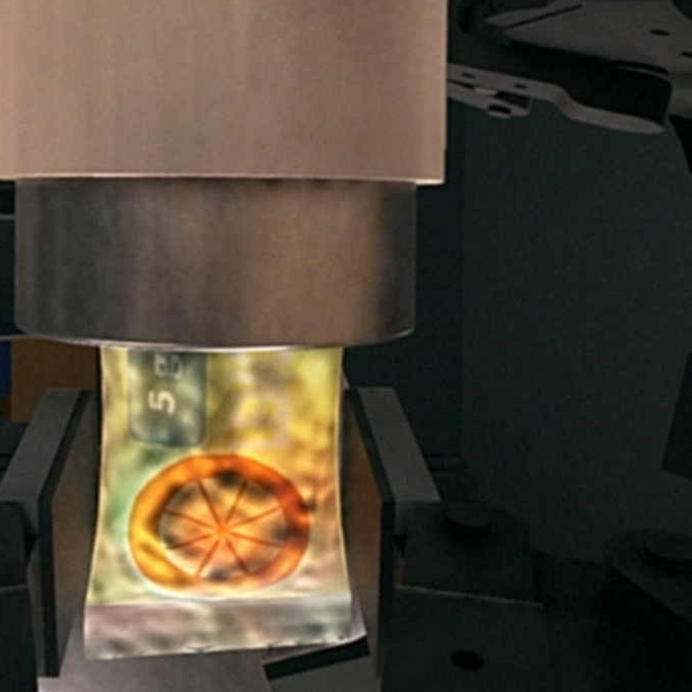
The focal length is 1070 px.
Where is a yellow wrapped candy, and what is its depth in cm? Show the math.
Pixel: (253, 523)
Endpoints: (99, 503), (338, 504)
Span in the image = √((338 - 99)² + (504 - 503)²) = 239 px
Actual span ≈ 3.4 cm
Depth = focal length × actual span / span in the image = 1070 × 3.4 / 239 = 15.2 cm
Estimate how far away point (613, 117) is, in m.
0.178
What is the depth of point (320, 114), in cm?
12.0
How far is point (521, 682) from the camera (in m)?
0.077
